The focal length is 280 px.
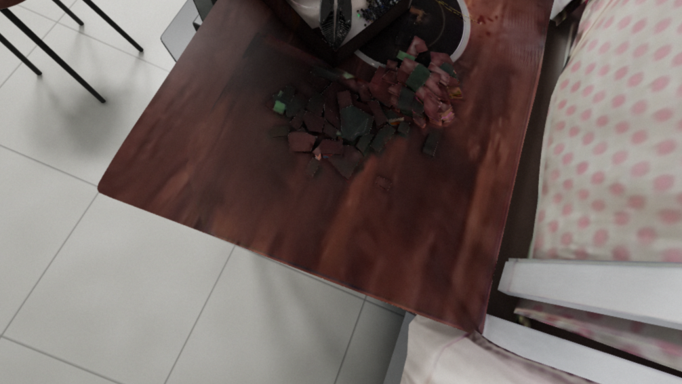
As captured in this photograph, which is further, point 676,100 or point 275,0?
point 275,0

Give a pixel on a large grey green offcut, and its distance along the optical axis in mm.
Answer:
(355, 119), 527 mm

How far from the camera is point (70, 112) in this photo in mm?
1197

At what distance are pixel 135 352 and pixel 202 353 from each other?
0.238 meters

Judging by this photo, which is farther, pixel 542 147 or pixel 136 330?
pixel 136 330

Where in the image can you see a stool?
(3, 7)

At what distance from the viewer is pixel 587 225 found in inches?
19.38

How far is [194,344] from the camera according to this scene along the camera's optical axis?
1.066 metres

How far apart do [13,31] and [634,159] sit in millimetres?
2218

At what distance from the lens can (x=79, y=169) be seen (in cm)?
115.2

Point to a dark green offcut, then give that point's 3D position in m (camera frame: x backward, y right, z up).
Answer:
(405,100), at (-0.547, 0.127, 0.183)

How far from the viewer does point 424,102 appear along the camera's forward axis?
0.548 meters

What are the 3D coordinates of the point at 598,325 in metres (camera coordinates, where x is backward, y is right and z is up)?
(-0.408, 0.380, -0.197)

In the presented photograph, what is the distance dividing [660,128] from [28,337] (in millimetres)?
1845

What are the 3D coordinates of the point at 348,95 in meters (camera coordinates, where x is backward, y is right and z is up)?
(-0.534, 0.015, 0.188)

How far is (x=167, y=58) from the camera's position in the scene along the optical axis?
1311 millimetres

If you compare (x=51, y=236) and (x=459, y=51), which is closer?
(x=459, y=51)

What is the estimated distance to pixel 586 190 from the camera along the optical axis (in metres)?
0.517

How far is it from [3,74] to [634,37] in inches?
84.50

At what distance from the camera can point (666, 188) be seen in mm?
392
